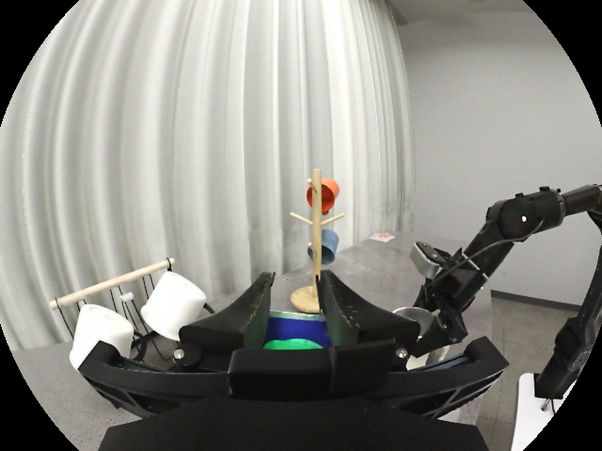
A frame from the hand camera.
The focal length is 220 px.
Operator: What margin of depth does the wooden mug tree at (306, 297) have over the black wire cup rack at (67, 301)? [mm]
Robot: 369 mm.
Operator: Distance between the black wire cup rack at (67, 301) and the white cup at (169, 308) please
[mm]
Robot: 172 mm.
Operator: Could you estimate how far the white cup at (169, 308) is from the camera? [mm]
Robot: 274 mm.
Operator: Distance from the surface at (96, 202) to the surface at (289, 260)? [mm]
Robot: 701 mm.
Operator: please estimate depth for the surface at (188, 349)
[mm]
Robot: 54 mm.
